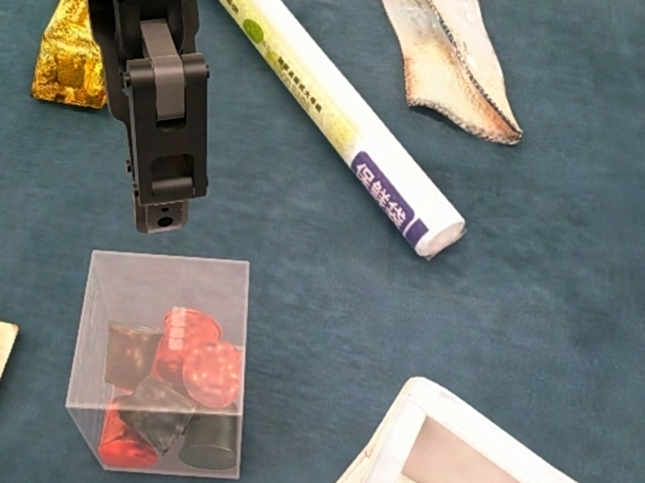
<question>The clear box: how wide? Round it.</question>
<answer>8cm</answer>
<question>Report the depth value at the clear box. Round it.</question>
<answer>38cm</answer>
